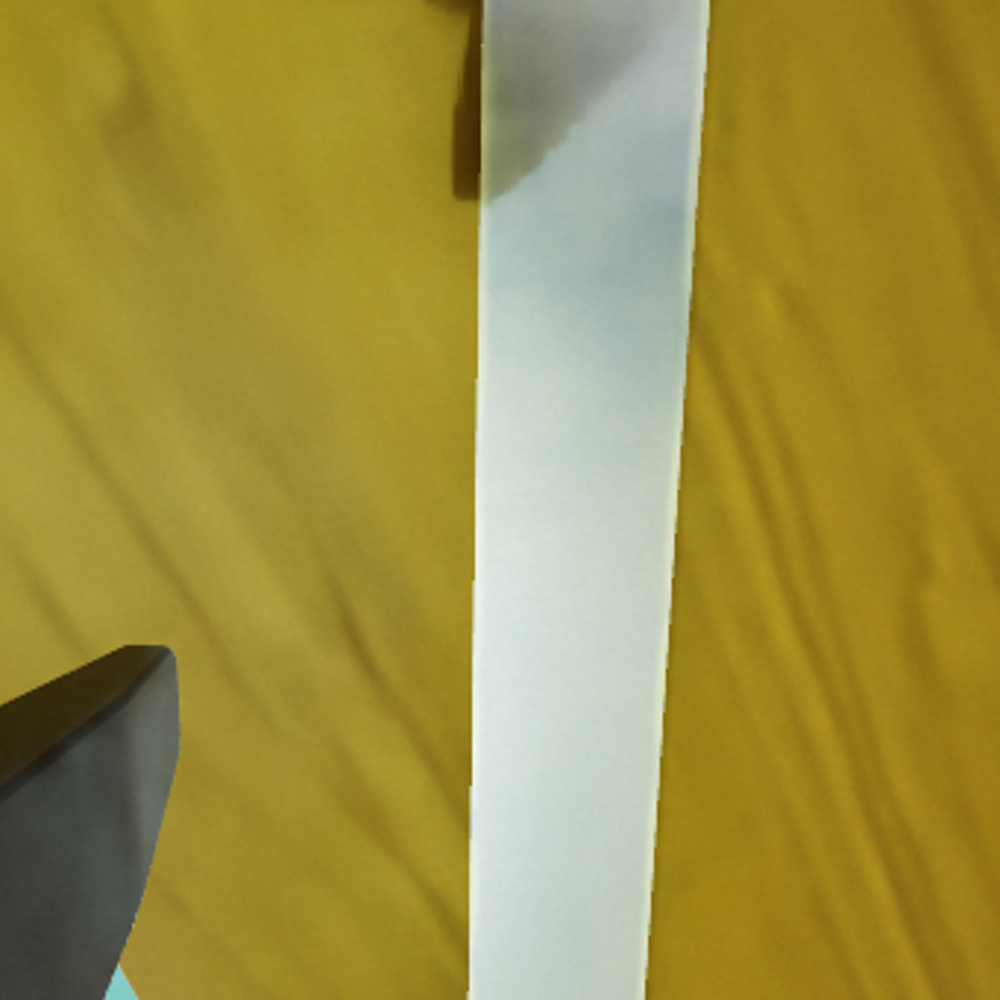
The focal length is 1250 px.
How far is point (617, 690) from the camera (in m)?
0.172
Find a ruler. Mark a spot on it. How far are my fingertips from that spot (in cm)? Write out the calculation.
Where the fingertips would meet: at (593, 716), depth ≈ 10.8 cm
Ruler: at (558, 655), depth ≈ 17.1 cm
Forward = object depth - fingertip depth = 17.1 - 10.8 = 6.3 cm
Right of the fingertips ≈ 0.3 cm
Down from the fingertips ≈ 0.7 cm
Total distance = sqrt(forward^2 + right^2 + down^2) = sqrt(6.3^2 + 0.3^2 + 0.7^2) = 6.3 cm
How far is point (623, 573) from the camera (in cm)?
16.7
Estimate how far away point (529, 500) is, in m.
0.164
